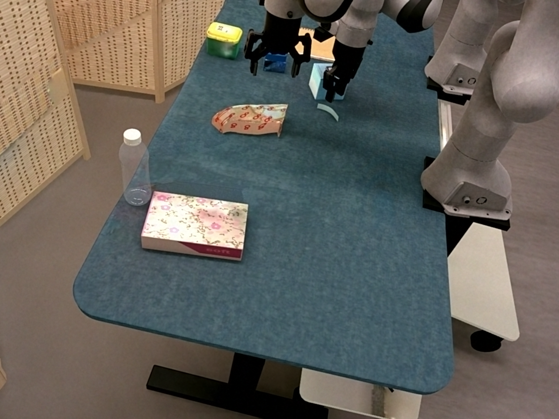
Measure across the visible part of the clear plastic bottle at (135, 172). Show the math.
Actual size ≈ 5.0 cm
Edges: (122, 174), (148, 172)
Size in pixels = √((148 − 122)² + (174 − 172)²) = 26 px
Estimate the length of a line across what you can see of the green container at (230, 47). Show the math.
Actual size ≈ 9.1 cm
Edges: (207, 47), (239, 46)
Size in pixels = √((239 − 207)² + (47 − 46)²) = 32 px
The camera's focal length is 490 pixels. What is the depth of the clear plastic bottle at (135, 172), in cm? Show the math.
Distance = focal length × actual size ÷ size in pixels = 490 × 5.0 ÷ 26 = 94.2 cm
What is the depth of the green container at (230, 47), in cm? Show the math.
Distance = focal length × actual size ÷ size in pixels = 490 × 9.1 ÷ 32 = 139.3 cm
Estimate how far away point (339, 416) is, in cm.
154.9
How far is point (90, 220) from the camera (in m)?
1.878
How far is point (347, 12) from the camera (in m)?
1.087
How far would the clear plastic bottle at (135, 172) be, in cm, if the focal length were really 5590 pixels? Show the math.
Distance = focal length × actual size ÷ size in pixels = 5590 × 5.0 ÷ 26 = 1075.0 cm
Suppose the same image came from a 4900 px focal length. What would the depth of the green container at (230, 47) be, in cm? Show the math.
Distance = focal length × actual size ÷ size in pixels = 4900 × 9.1 ÷ 32 = 1393.4 cm
